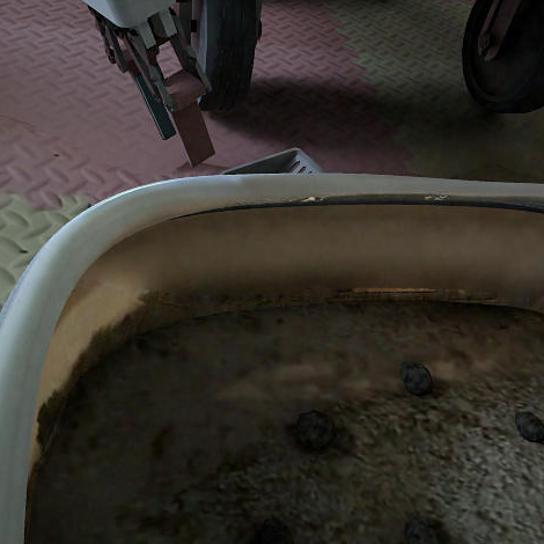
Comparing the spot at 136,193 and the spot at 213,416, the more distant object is the spot at 213,416.
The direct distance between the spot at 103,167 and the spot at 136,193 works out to 23.8 cm.
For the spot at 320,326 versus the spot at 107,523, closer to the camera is the spot at 107,523.
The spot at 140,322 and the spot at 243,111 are 33.2 cm apart.
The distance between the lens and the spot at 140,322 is 38.5 cm.
